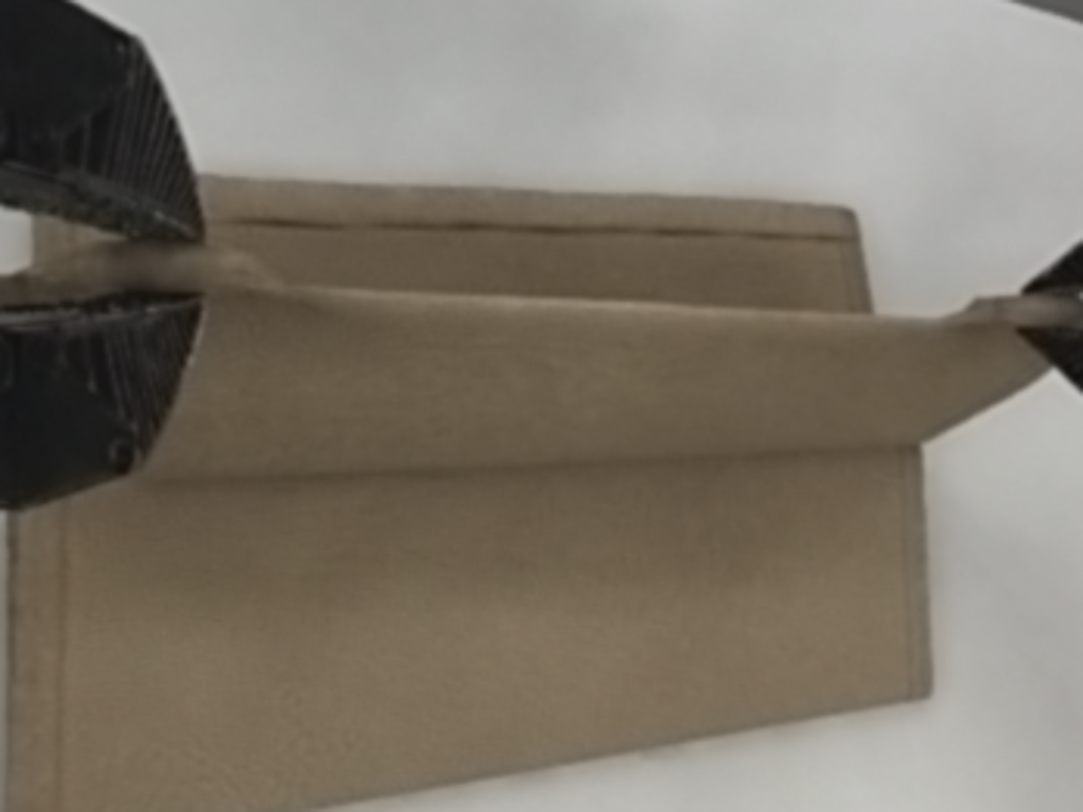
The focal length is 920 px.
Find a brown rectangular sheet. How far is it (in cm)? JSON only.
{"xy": [571, 402], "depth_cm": 27.8}
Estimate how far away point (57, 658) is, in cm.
26.6
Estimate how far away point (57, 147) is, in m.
0.13
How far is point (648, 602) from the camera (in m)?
0.34
